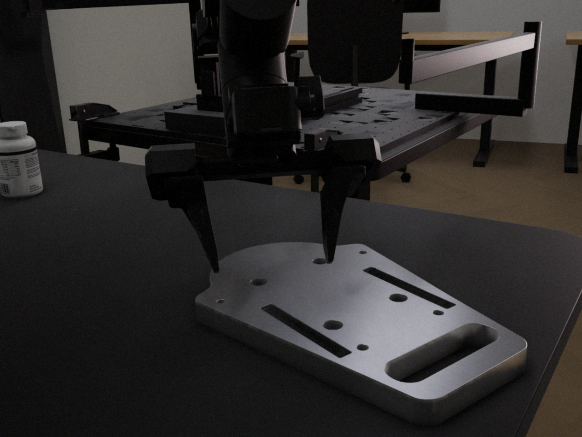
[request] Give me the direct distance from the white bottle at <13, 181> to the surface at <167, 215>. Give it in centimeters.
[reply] 24.3
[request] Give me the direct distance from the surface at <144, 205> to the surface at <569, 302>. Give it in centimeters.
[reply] 52.9
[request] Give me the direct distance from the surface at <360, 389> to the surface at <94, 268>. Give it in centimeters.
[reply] 33.9
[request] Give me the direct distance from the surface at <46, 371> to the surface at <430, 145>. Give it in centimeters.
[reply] 73.7
